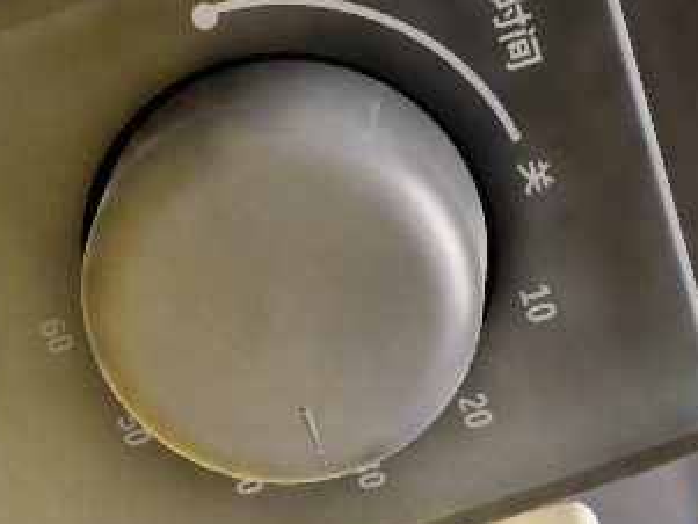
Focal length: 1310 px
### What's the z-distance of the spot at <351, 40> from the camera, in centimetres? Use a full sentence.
From the lens, the spot at <351, 40> is about 11.9 centimetres away.

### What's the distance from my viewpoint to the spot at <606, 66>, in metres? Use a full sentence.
In this image, the depth of the spot at <606, 66> is roughly 0.119 metres.

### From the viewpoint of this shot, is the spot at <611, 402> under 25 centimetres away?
Yes.

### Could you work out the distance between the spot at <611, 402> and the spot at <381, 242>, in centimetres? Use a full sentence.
Taking depth into account, the spot at <611, 402> and the spot at <381, 242> are 3.6 centimetres apart.

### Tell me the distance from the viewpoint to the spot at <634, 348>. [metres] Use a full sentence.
The distance between the lens and the spot at <634, 348> is 0.128 metres.

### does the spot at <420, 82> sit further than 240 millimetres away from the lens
No.

